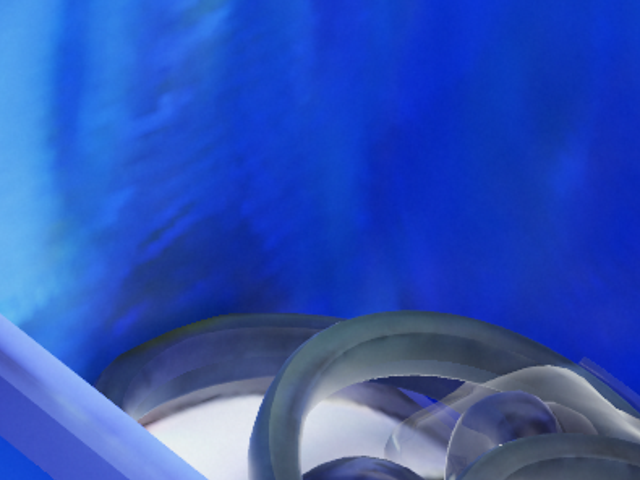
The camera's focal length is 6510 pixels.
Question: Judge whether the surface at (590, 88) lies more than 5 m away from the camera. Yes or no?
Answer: no

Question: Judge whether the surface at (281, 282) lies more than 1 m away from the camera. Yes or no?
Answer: yes

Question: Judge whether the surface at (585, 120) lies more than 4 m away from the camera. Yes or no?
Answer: no

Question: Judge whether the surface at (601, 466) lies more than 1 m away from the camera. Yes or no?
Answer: yes

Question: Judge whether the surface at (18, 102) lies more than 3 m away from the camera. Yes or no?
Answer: no

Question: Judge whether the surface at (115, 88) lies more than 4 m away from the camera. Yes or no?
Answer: no

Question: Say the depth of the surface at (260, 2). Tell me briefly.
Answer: In camera coordinates, the surface at (260, 2) has a depth of 2.26 m.

